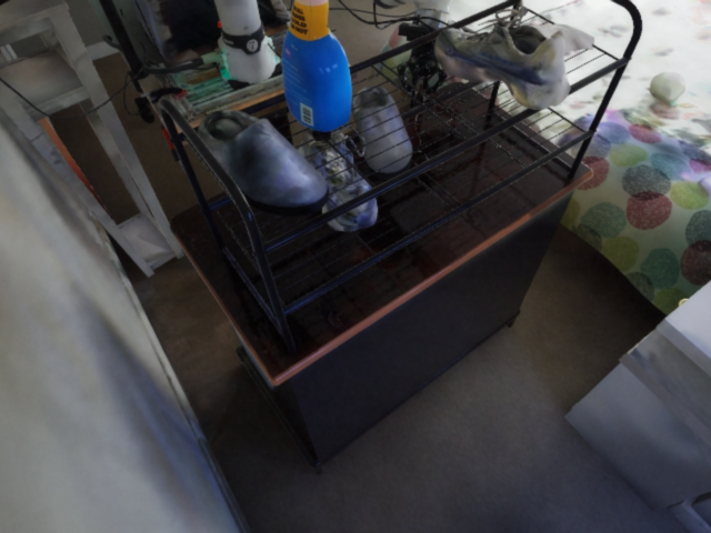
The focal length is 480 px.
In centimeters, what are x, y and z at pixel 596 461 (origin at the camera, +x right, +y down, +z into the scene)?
(77.0, 62.4, 151.7)

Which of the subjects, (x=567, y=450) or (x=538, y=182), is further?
(x=567, y=450)

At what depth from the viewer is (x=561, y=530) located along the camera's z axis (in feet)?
4.63

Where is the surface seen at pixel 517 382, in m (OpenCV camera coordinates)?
(0.569, 0.409, 1.680)

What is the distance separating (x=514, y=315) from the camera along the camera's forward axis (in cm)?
171.4

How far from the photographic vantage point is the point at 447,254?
104.0 cm

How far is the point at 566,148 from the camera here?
1.02 m

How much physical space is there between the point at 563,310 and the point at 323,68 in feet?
4.88

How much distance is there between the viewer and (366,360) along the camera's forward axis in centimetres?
111.3

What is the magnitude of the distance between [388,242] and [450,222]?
0.15m

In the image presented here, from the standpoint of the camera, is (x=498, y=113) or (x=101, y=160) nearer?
(x=498, y=113)

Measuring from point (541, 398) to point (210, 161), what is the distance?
4.712ft

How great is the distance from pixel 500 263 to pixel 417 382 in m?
0.49

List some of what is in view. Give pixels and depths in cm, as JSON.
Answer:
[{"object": "black metal shoe rack", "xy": [259, 248], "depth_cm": 64.8}, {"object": "blue cleaner spray bottle", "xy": [312, 56], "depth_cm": 70.7}, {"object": "gray sneaker", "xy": [529, 63], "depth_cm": 77.2}]

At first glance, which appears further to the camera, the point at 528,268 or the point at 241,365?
the point at 241,365

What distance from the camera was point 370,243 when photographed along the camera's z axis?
1.06 metres

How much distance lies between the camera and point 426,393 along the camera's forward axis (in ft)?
5.48

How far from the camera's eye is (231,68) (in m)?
1.44
